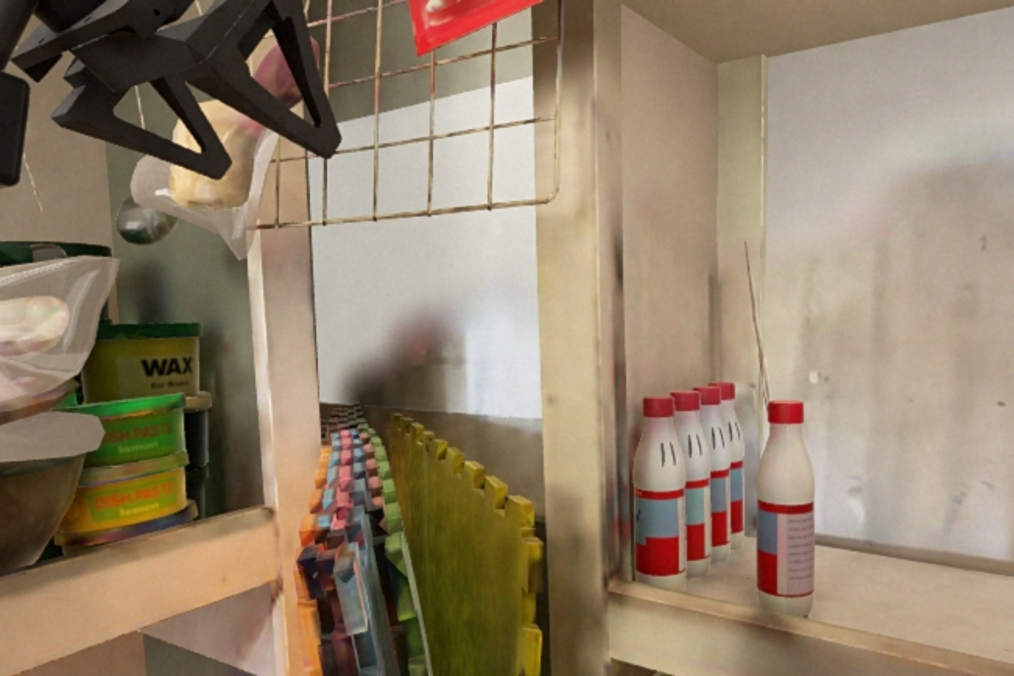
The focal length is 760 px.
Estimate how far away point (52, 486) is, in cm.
50.6
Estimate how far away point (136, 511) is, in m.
0.568
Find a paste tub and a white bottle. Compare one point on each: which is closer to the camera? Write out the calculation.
Paste tub: at (162, 494), depth ≈ 58.4 cm
White bottle: at (782, 468), depth ≈ 52.2 cm
Comparison: 52.2 < 58.4
Answer: white bottle
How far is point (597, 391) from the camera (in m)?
0.513
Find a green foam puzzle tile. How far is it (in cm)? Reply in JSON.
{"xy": [397, 536], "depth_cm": 41.3}
